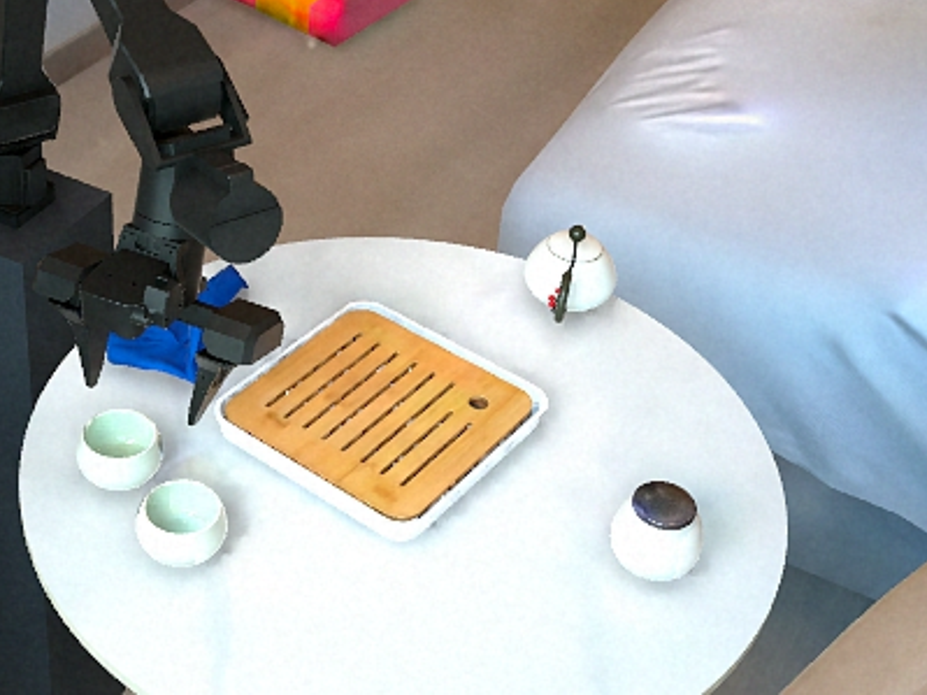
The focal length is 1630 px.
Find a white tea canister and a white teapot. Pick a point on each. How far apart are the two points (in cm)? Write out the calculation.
White tea canister: pixel (635, 552), depth ≈ 118.3 cm
White teapot: pixel (568, 289), depth ≈ 140.7 cm
Difference across the image ≈ 18.3 cm
Depth difference = 140.7 - 118.3 = 22.4 cm
Straight-line distance = √(difference across the image² + depth difference²) = √(18.3² + 22.4²) = 28.9 cm
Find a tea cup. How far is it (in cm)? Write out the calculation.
Position in the image: (105, 459)
Opposite edges: (76, 449), (164, 449)
Span in pixels = 164 - 76 = 88 px
Actual span ≈ 6.6 cm
Distance from the camera = focal length · actual span / span in pixels = 1630 · 6.6 / 88 = 122.2 cm
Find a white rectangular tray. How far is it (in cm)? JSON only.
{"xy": [245, 442], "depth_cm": 128.3}
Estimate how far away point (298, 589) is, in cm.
118.0
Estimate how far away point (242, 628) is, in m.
1.147
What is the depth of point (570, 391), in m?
1.375
